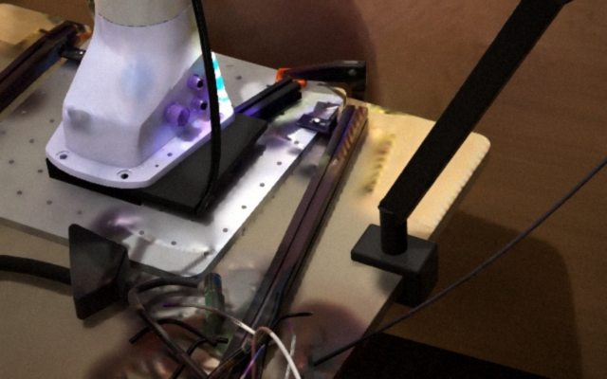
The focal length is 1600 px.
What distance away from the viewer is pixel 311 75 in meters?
1.86

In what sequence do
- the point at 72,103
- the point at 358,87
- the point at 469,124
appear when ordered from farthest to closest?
the point at 358,87 → the point at 72,103 → the point at 469,124

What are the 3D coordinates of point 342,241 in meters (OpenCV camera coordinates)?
(0.041, 0.054, 1.687)

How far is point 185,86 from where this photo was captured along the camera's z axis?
5.695ft

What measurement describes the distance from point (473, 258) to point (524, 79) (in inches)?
12.69

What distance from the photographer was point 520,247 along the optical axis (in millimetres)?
2082

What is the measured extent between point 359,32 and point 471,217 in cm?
30.0

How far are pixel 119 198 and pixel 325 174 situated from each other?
225 millimetres

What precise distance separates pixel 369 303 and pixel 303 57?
50.2cm

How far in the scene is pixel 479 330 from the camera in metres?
2.22

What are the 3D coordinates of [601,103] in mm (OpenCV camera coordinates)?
(350, -101, 1876)

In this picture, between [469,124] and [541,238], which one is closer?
[469,124]

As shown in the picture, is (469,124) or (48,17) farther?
(48,17)

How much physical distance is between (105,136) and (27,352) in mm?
255

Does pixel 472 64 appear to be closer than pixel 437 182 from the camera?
No

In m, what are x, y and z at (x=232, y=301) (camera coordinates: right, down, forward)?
(-0.072, 0.114, 1.628)

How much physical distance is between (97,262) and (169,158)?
17.0 cm

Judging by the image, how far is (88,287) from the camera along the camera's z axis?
62.49 inches

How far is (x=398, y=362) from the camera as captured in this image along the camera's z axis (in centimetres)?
265.8

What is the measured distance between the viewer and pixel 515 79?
1.91 metres

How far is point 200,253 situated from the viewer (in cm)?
166.7

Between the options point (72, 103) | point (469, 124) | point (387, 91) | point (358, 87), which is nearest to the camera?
point (469, 124)

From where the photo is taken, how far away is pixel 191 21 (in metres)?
1.72
